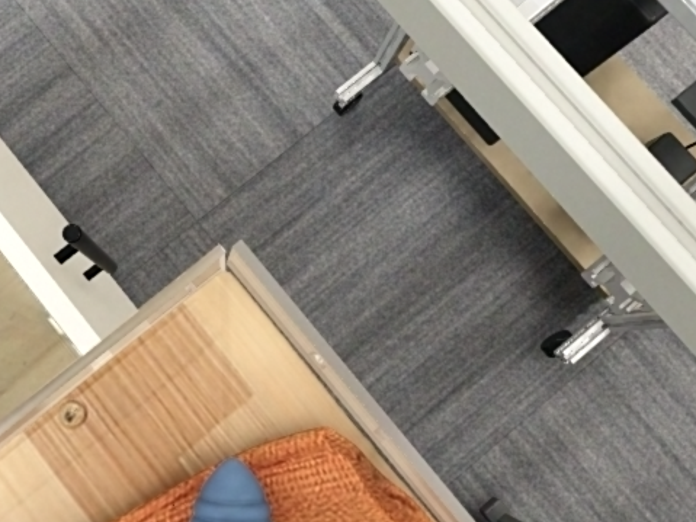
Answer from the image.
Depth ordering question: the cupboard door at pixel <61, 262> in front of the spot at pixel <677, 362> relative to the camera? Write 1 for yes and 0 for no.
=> 1
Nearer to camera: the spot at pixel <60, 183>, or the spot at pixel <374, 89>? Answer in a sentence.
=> Between the spot at pixel <60, 183> and the spot at pixel <374, 89>, the lens is nearest to the spot at pixel <60, 183>.
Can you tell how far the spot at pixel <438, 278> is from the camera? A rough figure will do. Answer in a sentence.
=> The distance between the camera and the spot at pixel <438, 278> comes out to 83cm.
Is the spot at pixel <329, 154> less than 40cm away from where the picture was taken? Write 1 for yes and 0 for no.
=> 0
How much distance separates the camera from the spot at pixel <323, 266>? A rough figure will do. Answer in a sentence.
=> From the lens, the spot at pixel <323, 266> is about 79cm away.
